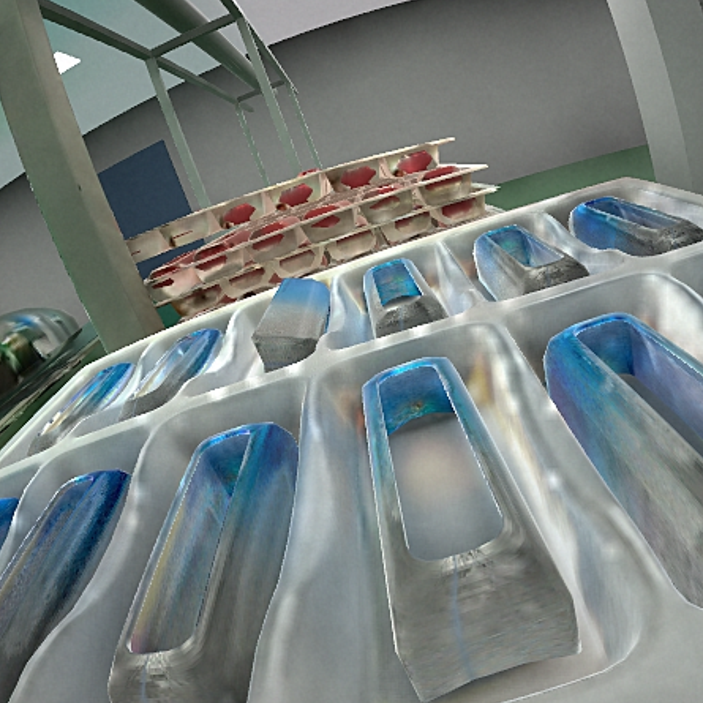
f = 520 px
Of the spot at 670,266 and the spot at 106,672, the one sitting further away is the spot at 670,266.
The camera's distance to the spot at 580,624 comes out to 67 millimeters.
The picture puts the spot at 51,493 at a depth of 146 millimeters.
The estimated distance from the spot at 563,670 to the spot at 106,672 is 82 millimeters.
The z-distance from the camera to the spot at 563,670 is 62 millimeters.
From the spot at 580,624 to the spot at 51,493 it is 154 millimeters.
In camera coordinates, the spot at 468,675 has a depth of 63 millimeters.
The depth at the spot at 209,548 is 115 millimeters.
